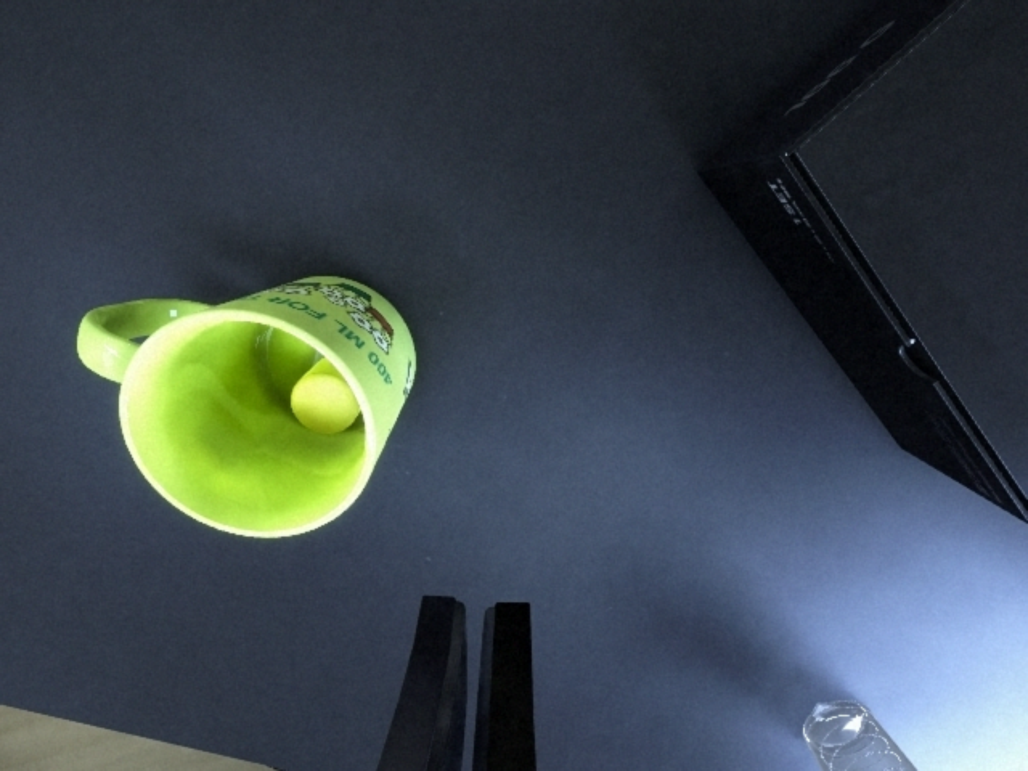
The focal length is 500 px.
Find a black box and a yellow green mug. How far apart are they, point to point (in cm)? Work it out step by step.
Black box: at (932, 426), depth ≈ 22.7 cm
Yellow green mug: at (244, 423), depth ≈ 23.1 cm
Offset across the image ≈ 31.1 cm
Depth offset = 23.1 − 22.7 = 0.4 cm
Straight-line distance = √(offset across the image² + depth offset²) = √(31.1² + 0.4²) = 31.1 cm
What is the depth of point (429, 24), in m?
0.216
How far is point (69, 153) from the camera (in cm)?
22.9
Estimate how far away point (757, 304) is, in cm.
26.0
